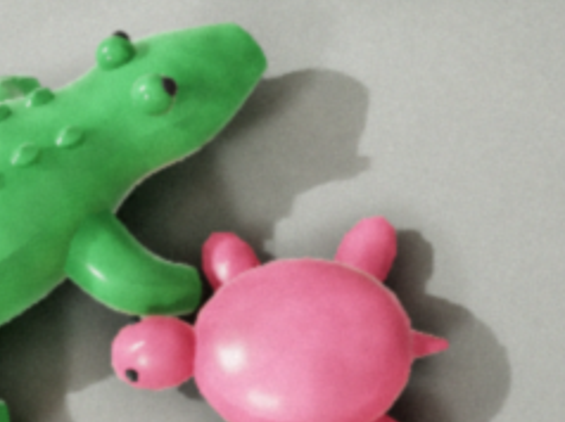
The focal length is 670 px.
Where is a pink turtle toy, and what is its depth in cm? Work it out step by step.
Pixel: (300, 380)
Opposite edges: (116, 374), (410, 367)
Size in the image = √((410 − 116)² + (374 − 367)²) = 294 px
Actual size ≈ 6.3 cm
Depth = focal length × actual size ÷ size in the image = 670 × 6.3 ÷ 294 = 14.4 cm
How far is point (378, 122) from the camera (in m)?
0.192
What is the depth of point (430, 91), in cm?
19.5
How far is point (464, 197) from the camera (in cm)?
17.5
